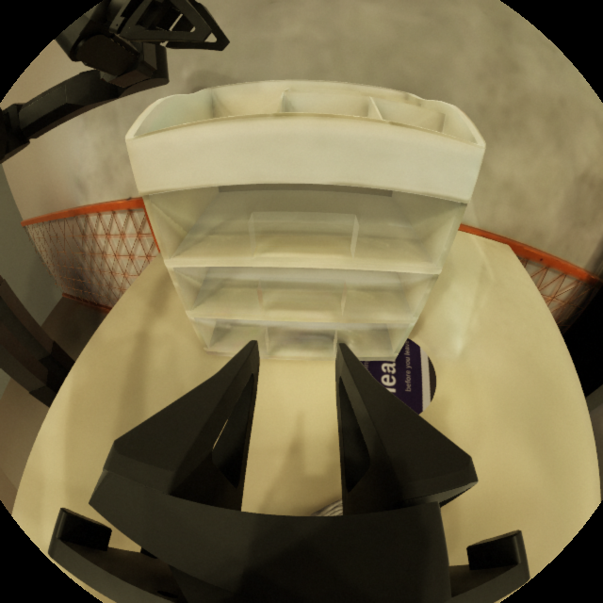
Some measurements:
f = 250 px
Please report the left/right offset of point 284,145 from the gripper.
Left: 9mm.
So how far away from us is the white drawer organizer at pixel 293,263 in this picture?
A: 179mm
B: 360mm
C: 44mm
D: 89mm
A
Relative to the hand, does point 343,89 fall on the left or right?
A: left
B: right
B
